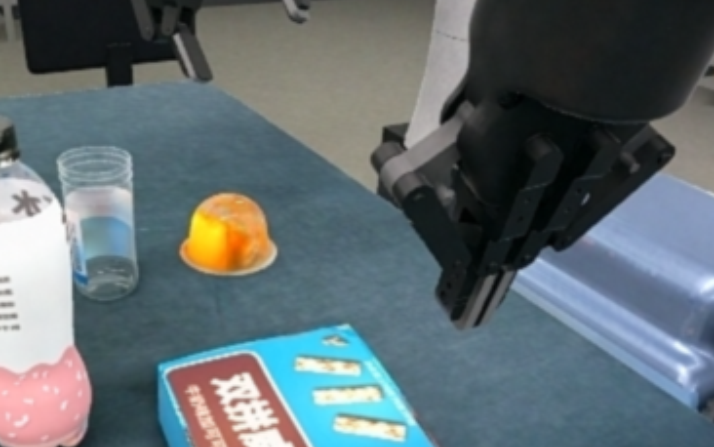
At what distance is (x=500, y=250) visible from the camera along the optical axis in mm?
293

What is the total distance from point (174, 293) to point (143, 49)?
1.442m

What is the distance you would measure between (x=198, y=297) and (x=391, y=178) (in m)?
0.413

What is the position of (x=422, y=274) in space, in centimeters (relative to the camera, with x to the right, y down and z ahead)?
(6.1, 4.8, 69.8)

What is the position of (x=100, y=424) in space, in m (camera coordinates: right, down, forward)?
(-0.172, 0.134, 0.484)

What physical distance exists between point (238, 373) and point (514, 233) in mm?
246

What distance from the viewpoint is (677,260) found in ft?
2.333

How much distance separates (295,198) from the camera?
819mm

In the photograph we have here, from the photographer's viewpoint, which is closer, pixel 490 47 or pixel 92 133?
pixel 490 47

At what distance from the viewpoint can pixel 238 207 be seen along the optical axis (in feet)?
2.201

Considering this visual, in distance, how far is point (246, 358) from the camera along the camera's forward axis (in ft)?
1.572

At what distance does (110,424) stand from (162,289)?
169mm

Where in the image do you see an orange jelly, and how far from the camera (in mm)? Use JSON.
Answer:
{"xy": [227, 225], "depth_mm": 660}

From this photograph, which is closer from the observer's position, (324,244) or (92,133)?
(324,244)

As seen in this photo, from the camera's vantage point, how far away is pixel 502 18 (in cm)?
22.8

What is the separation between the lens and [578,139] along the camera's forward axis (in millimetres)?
267

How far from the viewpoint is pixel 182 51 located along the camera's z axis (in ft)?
1.882

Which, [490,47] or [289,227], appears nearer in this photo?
[490,47]

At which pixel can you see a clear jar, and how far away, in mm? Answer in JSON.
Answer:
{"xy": [94, 194], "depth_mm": 565}
